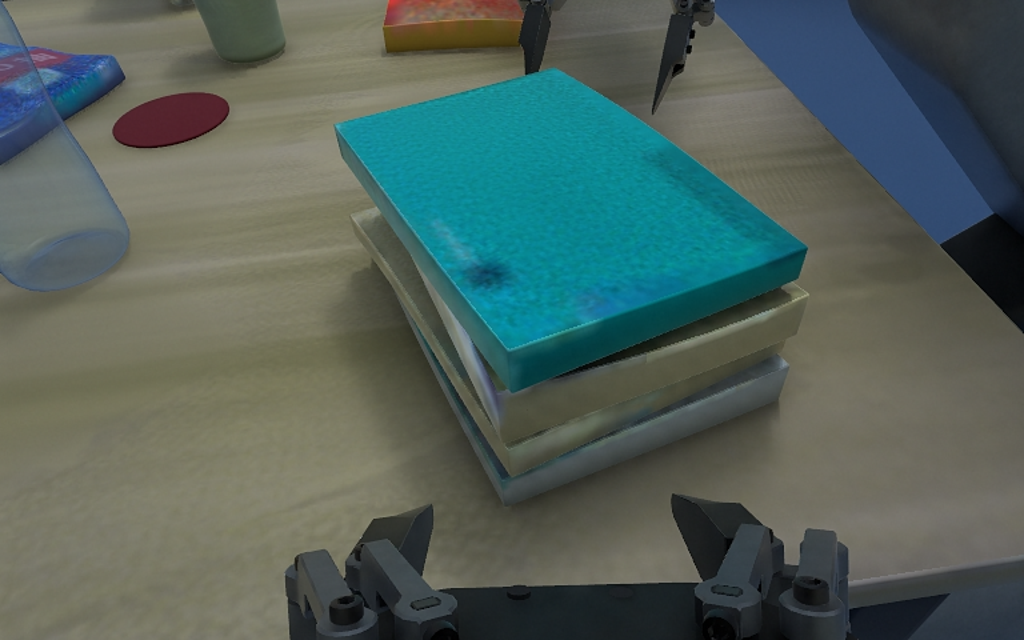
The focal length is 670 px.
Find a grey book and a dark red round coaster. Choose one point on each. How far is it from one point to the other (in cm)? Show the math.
Grey book: at (764, 382), depth ≈ 29.9 cm
Dark red round coaster: at (202, 111), depth ≈ 55.9 cm
Difference across the image ≈ 42.1 cm
Depth difference = 55.9 − 29.9 = 26.0 cm
Total distance = √(difference across the image² + depth difference²) = √(42.1² + 26.0²) = 49.5 cm
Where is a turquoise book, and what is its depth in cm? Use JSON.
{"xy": [526, 258], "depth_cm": 25.7}
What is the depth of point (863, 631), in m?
0.40
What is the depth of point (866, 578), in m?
0.25
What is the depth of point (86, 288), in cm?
40.4
